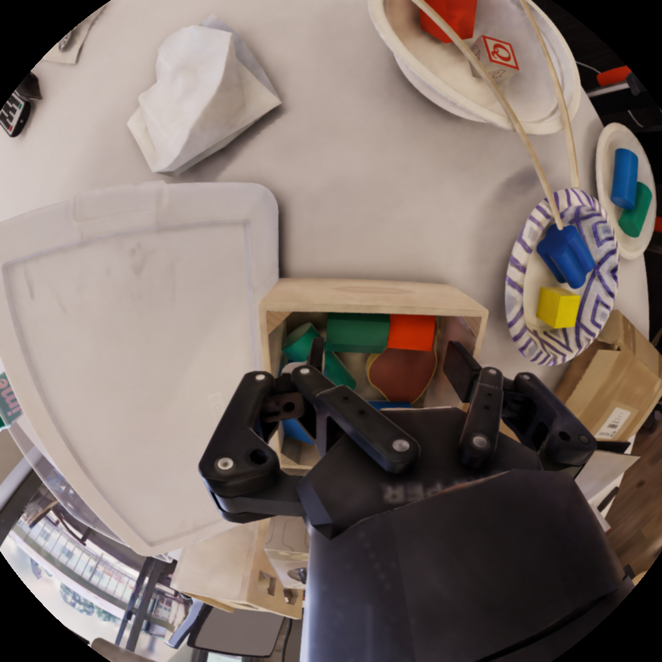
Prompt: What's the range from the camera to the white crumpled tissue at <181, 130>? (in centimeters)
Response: Looks like 12 cm.

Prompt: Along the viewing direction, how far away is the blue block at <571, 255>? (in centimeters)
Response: Around 15 cm.

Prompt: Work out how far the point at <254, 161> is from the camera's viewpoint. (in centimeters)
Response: Depth: 16 cm.

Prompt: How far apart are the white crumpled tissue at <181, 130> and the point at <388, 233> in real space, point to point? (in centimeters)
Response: That's roughly 16 cm.

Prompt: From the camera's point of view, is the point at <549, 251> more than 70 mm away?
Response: Yes.

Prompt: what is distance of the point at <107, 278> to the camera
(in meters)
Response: I'd estimate 0.12 m.

